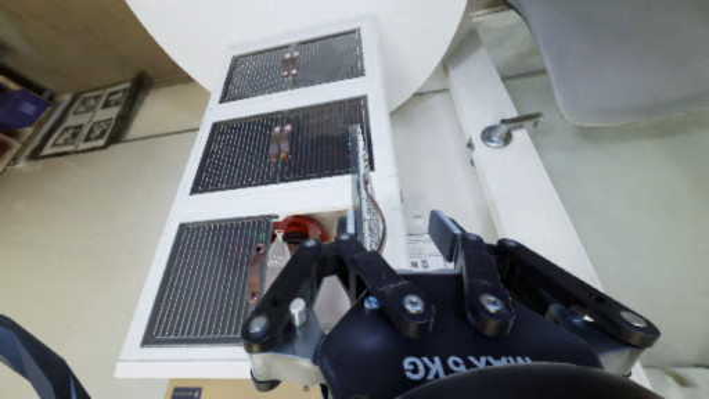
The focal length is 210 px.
The distance from the camera to pixel 705,58 is 0.53 m.
Seen from the camera, pixel 367,272 lies at a depth of 0.09 m.
Of pixel 547,394 and pixel 114,205, the one with the larger depth is pixel 114,205.
Comparing pixel 489,356 with pixel 418,157, the object at greater depth is pixel 418,157.
Relative to the camera, pixel 303,340 sits at a depth of 0.07 m.
